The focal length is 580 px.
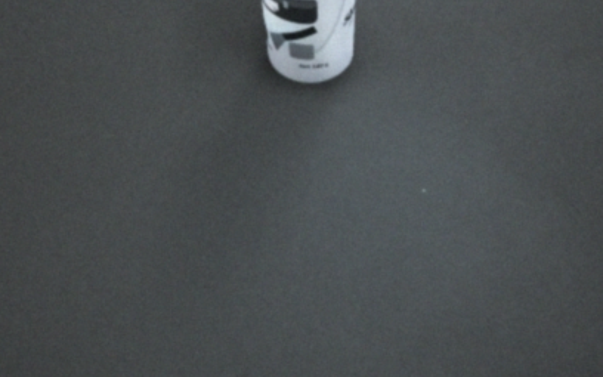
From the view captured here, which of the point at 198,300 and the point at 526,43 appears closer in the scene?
the point at 198,300

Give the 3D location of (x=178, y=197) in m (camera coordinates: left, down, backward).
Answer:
(0.065, 0.005, -0.311)

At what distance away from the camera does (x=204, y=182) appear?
316mm

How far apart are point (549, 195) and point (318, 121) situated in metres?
0.135

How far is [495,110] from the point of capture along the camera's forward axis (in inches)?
13.21

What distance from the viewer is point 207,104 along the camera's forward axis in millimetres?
346

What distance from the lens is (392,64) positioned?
0.358 m

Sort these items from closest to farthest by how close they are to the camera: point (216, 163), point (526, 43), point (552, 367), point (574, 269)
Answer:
point (552, 367), point (574, 269), point (216, 163), point (526, 43)

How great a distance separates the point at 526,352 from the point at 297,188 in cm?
14.1

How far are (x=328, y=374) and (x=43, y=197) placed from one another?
0.580 feet

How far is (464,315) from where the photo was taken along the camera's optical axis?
26.8cm

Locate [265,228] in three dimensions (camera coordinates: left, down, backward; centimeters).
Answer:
(1.8, 2.1, -29.9)

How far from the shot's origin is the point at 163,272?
0.945 ft

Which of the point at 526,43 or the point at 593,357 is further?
the point at 526,43

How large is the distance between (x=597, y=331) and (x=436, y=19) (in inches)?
8.68

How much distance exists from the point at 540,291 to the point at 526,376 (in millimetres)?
43

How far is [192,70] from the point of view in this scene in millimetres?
361

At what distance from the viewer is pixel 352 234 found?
0.967 feet

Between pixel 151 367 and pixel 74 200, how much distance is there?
0.103m

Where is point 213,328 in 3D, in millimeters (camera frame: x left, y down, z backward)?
(41, 66, -271)

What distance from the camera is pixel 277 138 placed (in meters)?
0.330

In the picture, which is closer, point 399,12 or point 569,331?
point 569,331

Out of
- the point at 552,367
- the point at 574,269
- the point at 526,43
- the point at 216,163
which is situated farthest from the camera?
the point at 526,43
